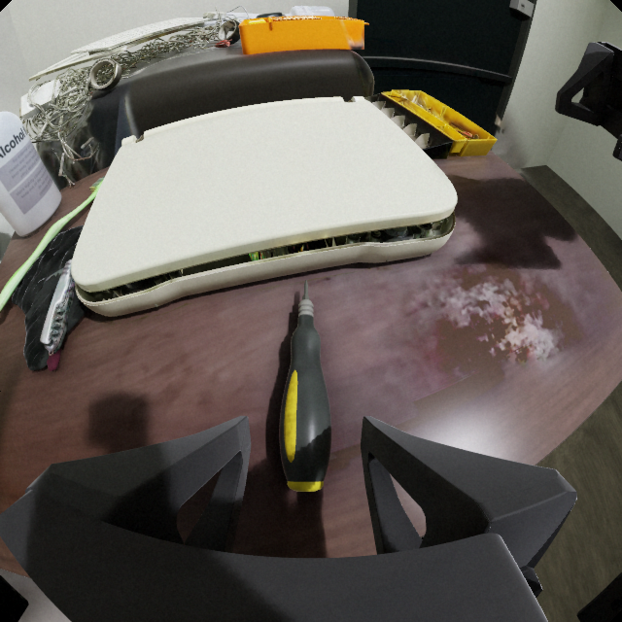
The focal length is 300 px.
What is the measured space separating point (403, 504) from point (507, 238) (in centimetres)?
21.1

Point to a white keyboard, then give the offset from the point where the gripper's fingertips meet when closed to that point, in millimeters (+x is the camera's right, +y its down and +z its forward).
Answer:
[103, 45], offset (-257, -377, 93)

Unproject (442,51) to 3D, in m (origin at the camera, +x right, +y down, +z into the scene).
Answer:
(0.532, -1.047, 0.793)

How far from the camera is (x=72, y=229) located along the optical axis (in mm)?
200

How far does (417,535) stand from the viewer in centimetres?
6.6

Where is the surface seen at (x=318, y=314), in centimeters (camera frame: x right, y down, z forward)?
(0.4, 0.2, 16.7)

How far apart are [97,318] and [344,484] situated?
0.182m

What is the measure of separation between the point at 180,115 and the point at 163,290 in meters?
0.257

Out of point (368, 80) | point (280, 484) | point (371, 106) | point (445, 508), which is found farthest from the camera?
point (368, 80)

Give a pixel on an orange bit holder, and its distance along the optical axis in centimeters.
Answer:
[324, 26], 25.3 centimeters

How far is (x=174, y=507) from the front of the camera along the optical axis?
0.141ft

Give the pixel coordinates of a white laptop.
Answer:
(204, 169)

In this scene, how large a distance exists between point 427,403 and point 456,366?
0.028 m

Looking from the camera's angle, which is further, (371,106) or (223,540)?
(371,106)

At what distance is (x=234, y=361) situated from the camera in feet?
0.499

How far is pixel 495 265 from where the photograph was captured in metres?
0.187

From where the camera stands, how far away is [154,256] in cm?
14.3

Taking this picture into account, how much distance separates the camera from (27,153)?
16.9 centimetres

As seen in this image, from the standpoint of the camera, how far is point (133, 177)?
0.188m

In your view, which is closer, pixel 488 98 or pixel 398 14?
pixel 398 14
